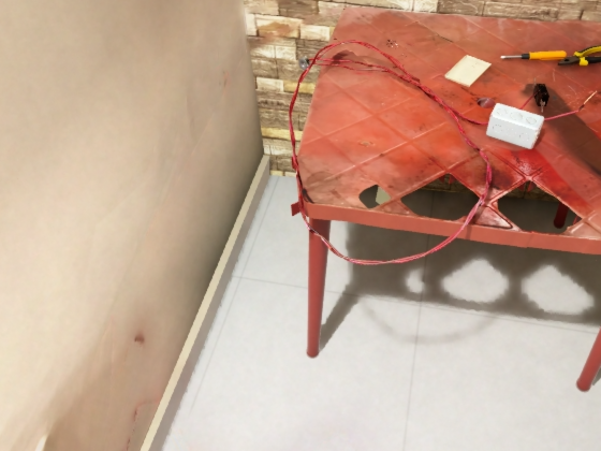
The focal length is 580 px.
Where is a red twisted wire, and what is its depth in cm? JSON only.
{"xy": [308, 63], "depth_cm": 148.0}
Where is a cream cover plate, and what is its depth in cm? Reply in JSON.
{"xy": [465, 72], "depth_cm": 146.4}
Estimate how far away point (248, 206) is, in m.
2.01
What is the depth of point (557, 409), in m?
1.63
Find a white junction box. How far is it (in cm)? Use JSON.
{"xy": [501, 115], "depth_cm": 125.5}
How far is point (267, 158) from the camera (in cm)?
217.5
